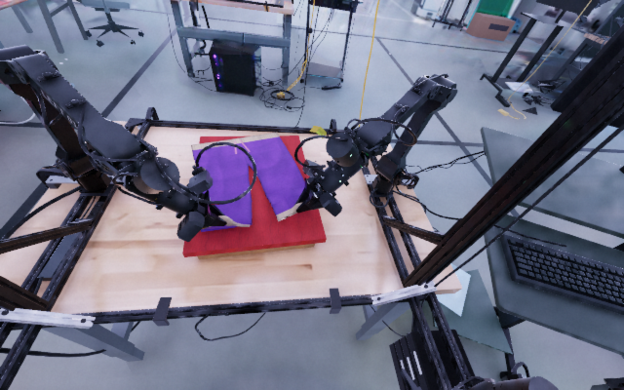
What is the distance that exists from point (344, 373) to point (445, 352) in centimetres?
83.0

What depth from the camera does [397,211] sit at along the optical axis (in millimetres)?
864

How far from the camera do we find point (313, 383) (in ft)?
3.936

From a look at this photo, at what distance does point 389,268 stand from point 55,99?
32.09 inches

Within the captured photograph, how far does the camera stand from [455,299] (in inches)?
57.72

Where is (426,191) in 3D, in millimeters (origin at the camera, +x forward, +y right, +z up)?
(2209, 1008, 30)

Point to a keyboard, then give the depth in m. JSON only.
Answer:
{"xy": [582, 276], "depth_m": 0.713}

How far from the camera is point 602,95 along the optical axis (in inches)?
10.93

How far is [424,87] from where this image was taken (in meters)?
0.588

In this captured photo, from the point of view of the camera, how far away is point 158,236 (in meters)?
0.705

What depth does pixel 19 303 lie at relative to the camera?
18.89 inches

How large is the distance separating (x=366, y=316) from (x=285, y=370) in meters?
0.472

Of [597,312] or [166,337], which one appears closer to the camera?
[597,312]

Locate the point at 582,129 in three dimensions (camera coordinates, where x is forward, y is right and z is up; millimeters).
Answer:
(294, 317, 77)

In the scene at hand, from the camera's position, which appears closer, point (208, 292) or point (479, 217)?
point (479, 217)

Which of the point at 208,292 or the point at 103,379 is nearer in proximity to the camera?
the point at 208,292

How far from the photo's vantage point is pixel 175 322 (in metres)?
1.296

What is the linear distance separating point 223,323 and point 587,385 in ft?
6.476
